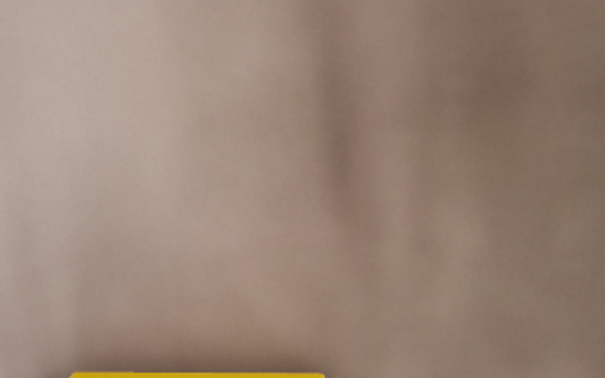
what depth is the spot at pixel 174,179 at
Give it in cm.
17.0 centimetres
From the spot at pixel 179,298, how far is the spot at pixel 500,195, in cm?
7.9 centimetres
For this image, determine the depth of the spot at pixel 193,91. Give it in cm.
16.8 centimetres
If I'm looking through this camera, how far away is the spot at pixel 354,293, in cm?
17.7 centimetres
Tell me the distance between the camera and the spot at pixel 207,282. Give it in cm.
17.4 centimetres
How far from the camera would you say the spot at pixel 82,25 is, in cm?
16.5 centimetres
